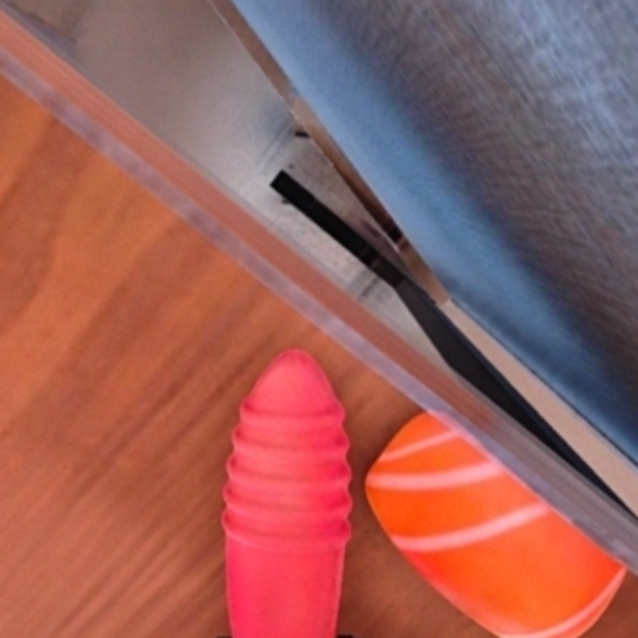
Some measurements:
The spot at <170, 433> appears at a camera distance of 0.131 meters.
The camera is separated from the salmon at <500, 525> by 0.106 meters.
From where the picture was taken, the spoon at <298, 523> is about 0.092 meters away.
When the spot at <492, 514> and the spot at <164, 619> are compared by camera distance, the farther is the spot at <164, 619>.
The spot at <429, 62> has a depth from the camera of 0.190 meters.
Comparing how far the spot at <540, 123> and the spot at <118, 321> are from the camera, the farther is the spot at <540, 123>.
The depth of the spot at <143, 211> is 0.118 meters.
